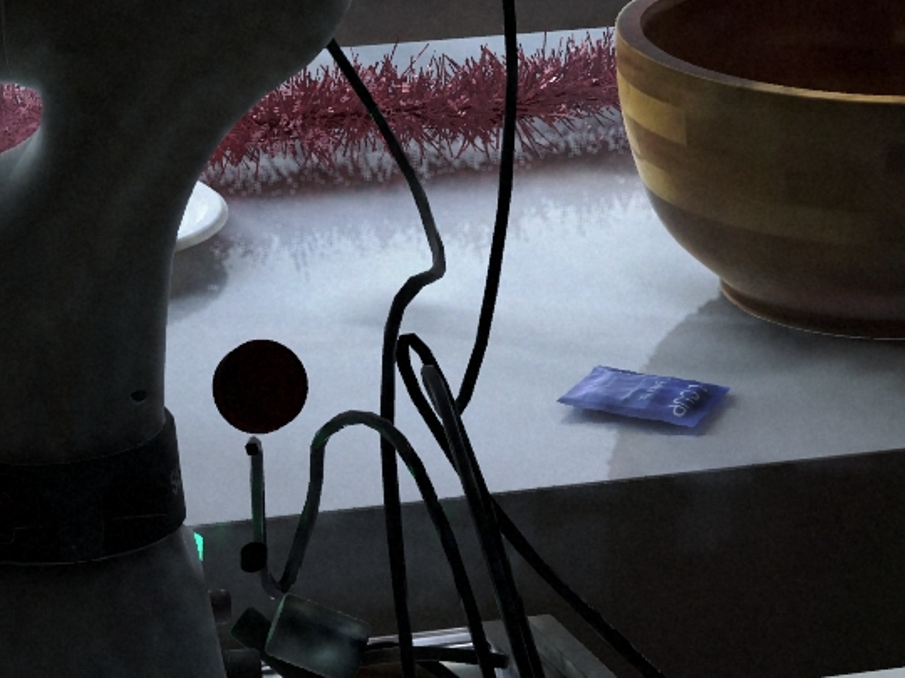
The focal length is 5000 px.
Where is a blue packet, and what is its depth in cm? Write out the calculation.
Pixel: (590, 392)
Edge pixels: (576, 383), (712, 407)
Span in the image = √((712 − 576)² + (407 − 383)²) = 138 px
Physical span ≈ 7.2 cm
Depth = focal length × physical span / span in the image = 5000 × 7.2 / 138 = 260.9 cm
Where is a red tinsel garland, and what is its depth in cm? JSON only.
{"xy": [406, 101], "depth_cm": 297.9}
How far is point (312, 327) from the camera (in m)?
2.671
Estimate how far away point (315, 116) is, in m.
2.957
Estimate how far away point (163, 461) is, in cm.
195.0
